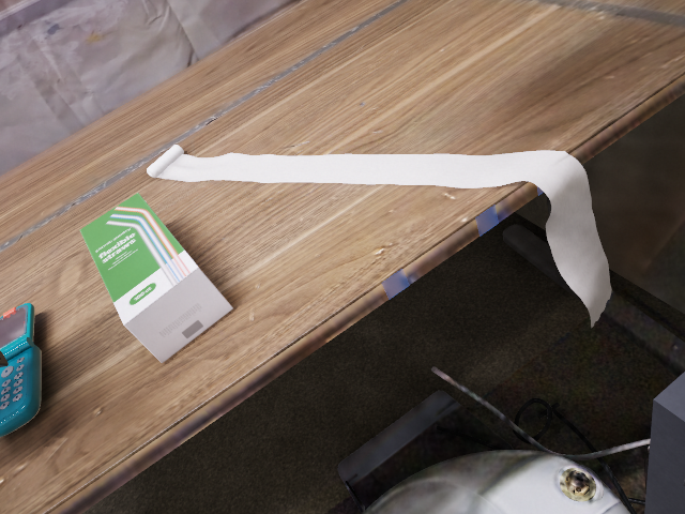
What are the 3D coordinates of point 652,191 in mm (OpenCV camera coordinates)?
(627, -133, 1094)

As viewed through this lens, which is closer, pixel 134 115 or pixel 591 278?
pixel 591 278

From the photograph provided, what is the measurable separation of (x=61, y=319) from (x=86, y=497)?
21.9cm

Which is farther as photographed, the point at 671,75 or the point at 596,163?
the point at 596,163

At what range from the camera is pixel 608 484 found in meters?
1.06

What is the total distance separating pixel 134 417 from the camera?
0.43m

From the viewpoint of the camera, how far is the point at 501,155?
0.50 metres

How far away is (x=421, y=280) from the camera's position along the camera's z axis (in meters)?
1.60

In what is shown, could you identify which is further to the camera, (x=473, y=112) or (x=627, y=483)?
(x=627, y=483)

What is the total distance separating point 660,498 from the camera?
0.38m

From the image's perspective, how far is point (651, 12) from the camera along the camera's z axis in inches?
22.86

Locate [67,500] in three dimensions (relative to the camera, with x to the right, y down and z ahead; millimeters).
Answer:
(-206, 182, 402)

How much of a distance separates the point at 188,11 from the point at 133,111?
20.5cm

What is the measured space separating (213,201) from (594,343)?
3.354 ft

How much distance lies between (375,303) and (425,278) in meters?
1.16

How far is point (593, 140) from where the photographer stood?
0.48 metres

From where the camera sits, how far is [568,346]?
1.29 metres
